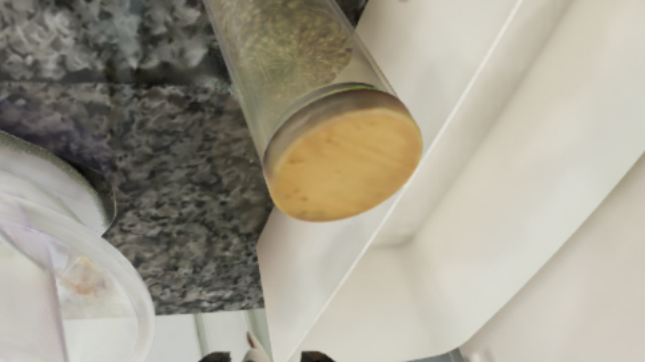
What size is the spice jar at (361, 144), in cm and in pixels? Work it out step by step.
Physical size ≈ 5.1 cm
Edges: (269, 191), (413, 119)
Apparent size = √((413 − 269)² + (191 − 119)²) = 161 px
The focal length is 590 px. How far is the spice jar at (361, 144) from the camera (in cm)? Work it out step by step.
Distance from the camera = focal length × physical size ÷ apparent size = 590 × 5.1 ÷ 161 = 18.7 cm
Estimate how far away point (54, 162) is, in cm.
30.9
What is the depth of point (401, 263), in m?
0.482
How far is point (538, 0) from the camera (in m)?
0.323
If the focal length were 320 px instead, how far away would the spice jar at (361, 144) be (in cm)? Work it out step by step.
Distance from the camera = focal length × physical size ÷ apparent size = 320 × 5.1 ÷ 161 = 10.1 cm
